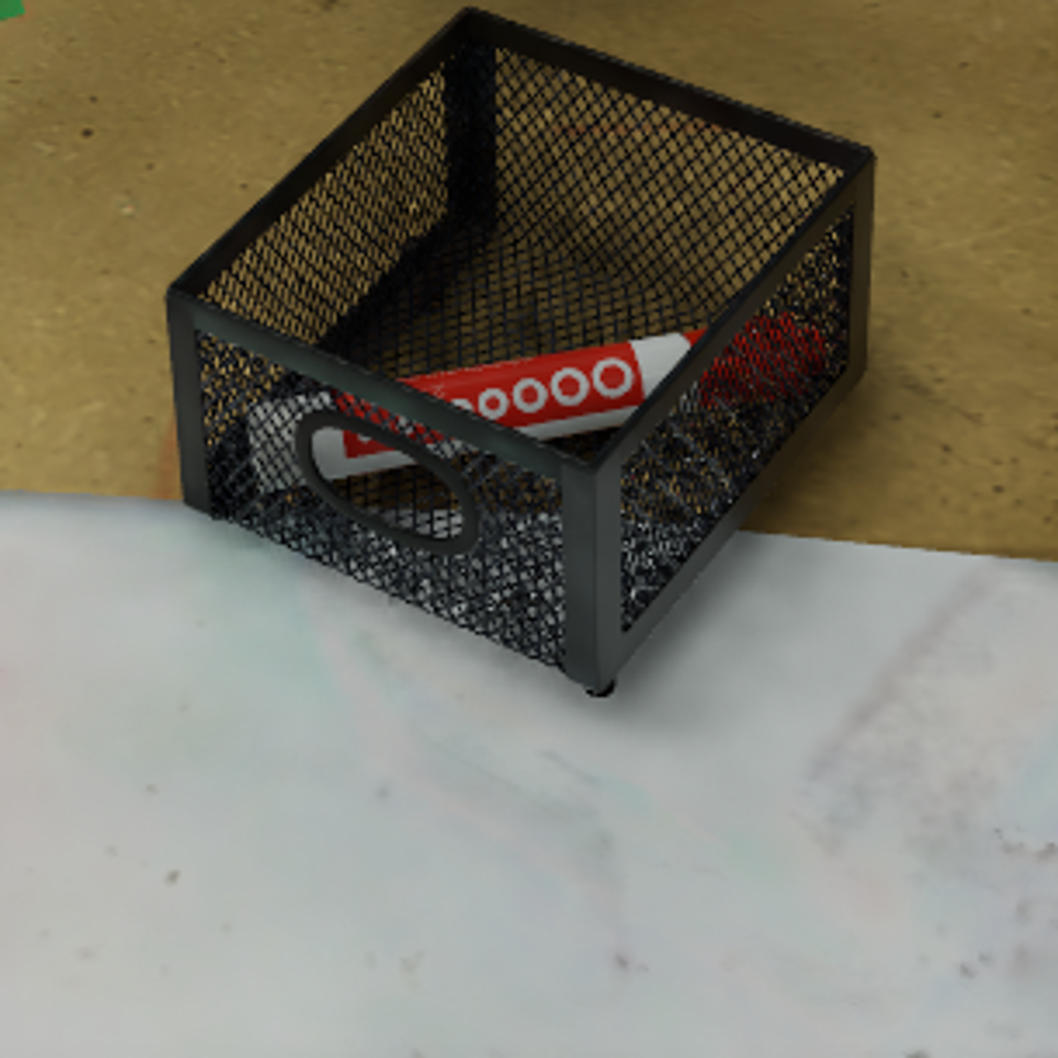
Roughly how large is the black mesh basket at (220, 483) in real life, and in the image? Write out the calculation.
Physical span: about 12.2 cm
Opposite edges: (260, 201), (800, 454)
Span in the image = sqrt((800 - 260)^2 + (454 - 201)^2) = 596 px
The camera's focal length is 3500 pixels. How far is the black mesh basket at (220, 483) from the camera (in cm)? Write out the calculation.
Depth = focal length * physical span / span in the image = 3500 * 12.2 / 596 = 71.6 cm
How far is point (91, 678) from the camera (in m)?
0.697
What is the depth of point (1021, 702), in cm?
67.4
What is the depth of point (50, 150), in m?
0.816
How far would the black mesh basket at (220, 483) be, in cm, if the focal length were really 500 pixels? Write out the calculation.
Depth = focal length * physical span / span in the image = 500 * 12.2 / 596 = 10.2 cm
